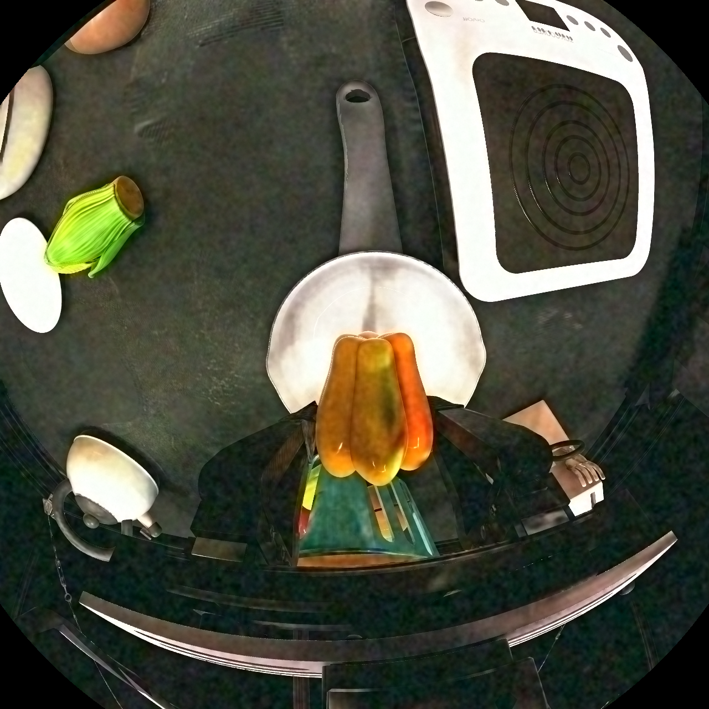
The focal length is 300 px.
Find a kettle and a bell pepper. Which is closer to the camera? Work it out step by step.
Kettle: at (118, 472), depth ≈ 22.0 cm
Bell pepper: at (368, 436), depth ≈ 10.0 cm
Depths: 10.0 < 22.0
Closer: bell pepper
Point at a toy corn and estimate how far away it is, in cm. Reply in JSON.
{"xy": [102, 221], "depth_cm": 10.1}
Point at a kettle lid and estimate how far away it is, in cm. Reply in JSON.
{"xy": [93, 513], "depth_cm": 19.5}
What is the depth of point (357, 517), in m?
0.173
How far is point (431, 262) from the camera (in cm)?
16.5
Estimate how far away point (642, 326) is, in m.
0.198
